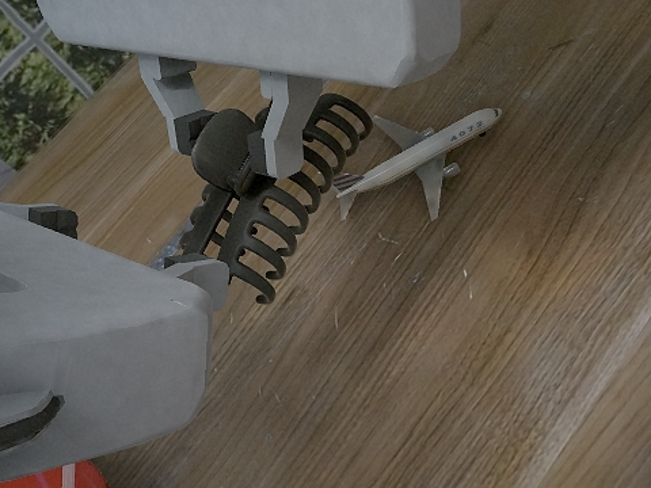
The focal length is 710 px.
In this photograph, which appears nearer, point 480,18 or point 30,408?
point 30,408

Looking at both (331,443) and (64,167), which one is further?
(64,167)

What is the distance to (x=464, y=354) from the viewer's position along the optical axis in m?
0.454

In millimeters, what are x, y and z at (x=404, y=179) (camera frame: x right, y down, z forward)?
(62, -51, 555)

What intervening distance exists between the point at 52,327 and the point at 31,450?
1.07 inches

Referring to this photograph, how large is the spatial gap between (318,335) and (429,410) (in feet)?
0.334

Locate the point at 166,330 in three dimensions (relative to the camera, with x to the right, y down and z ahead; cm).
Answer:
(-3.8, 2.0, 16.8)

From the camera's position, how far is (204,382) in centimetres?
18.2

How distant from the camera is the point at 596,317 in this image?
43.4 centimetres

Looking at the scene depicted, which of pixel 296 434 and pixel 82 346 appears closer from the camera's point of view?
pixel 82 346

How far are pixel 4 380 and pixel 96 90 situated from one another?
717 millimetres

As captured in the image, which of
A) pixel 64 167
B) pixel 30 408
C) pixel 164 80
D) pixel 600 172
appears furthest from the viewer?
pixel 64 167

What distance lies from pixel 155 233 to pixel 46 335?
0.494 meters

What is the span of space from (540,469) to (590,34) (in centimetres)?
34.9

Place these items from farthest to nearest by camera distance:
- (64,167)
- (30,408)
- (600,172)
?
(64,167) > (600,172) > (30,408)

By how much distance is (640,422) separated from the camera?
1.285 feet

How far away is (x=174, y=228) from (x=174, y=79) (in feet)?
1.057

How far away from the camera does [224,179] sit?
31.5 centimetres

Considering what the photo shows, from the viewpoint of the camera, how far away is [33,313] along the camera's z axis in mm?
152

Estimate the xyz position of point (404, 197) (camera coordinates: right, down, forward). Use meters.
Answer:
(0.061, -0.036, 0.545)

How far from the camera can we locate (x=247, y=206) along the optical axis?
12.25 inches

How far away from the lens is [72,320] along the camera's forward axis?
153mm

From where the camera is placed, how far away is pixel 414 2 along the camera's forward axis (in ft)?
0.698
